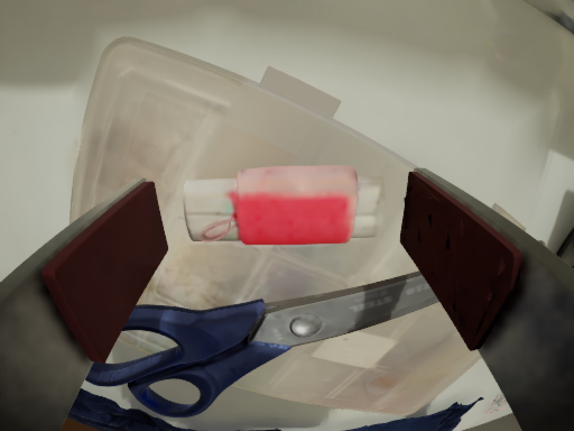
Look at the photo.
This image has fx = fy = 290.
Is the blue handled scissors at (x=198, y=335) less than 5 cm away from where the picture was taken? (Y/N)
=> N
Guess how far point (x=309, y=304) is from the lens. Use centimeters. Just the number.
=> 8.3
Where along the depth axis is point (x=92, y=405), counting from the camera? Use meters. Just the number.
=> 0.172
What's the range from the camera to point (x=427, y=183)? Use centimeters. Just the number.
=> 6.1
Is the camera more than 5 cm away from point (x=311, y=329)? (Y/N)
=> Y
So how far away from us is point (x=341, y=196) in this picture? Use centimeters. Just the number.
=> 6.9
